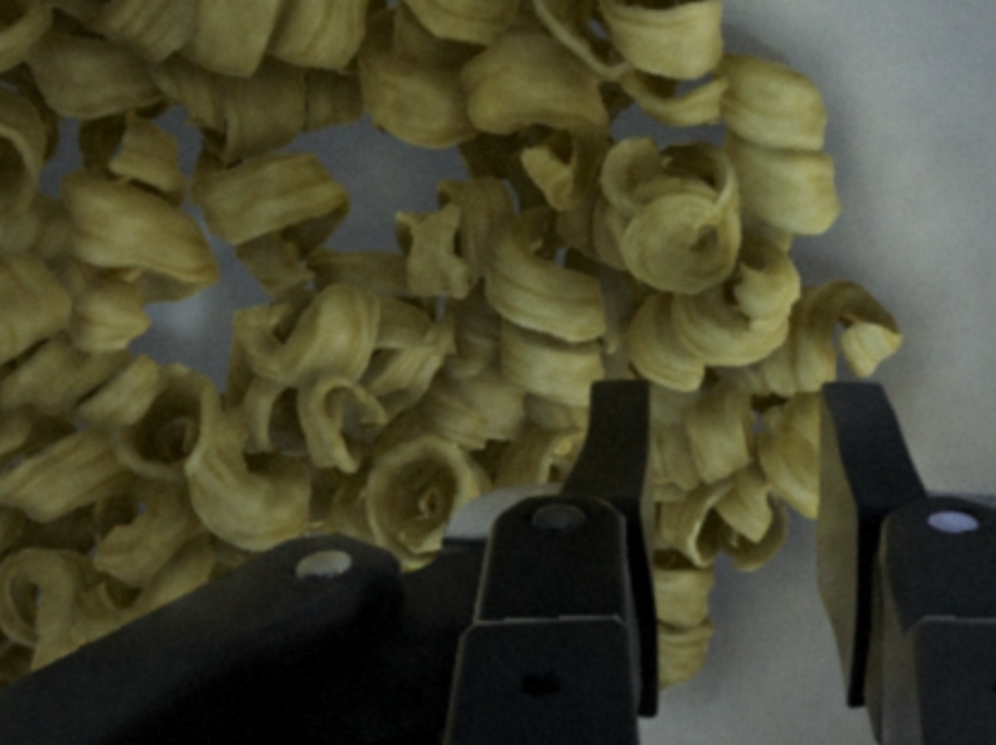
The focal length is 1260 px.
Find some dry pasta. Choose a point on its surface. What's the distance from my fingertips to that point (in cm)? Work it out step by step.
Where the fingertips would meet: at (735, 458), depth ≈ 15.6 cm
Dry pasta: at (548, 313), depth ≈ 18.6 cm
Ahead = object depth − fingertip depth = 18.6 − 15.6 = 3.0 cm
Right of the fingertips ≈ -2.6 cm
Down from the fingertips ≈ -1.9 cm
Straight-line distance = √(ahead² + right² + down²) = √(3.0² + (-2.6)² + (-1.9)²) = 4.4 cm
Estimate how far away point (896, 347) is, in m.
0.19
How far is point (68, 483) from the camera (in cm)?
18.5
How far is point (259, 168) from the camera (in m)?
0.18
